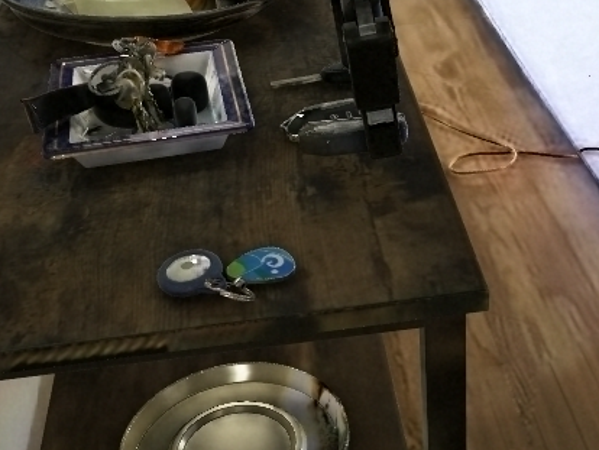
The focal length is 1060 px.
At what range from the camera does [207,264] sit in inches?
24.52

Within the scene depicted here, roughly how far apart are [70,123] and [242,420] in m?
0.37

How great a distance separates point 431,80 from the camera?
257.5 cm

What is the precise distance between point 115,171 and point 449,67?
77.92 inches

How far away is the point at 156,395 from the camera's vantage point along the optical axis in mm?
1025

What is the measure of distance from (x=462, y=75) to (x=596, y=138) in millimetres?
452

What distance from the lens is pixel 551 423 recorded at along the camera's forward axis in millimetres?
1556

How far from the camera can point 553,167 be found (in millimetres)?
2175

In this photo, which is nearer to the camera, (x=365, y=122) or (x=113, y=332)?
(x=113, y=332)

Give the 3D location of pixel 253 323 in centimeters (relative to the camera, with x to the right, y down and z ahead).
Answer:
(-2.5, 5.4, 59.3)

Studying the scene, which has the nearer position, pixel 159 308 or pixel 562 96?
pixel 159 308

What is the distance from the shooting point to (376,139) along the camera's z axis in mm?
670

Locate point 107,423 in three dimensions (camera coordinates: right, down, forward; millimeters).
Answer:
(-179, 186, 1031)

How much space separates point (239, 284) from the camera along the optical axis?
610mm

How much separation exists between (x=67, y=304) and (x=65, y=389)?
0.48m

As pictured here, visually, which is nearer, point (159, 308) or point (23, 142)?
point (159, 308)

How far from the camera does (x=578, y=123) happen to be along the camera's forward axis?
2.31 meters
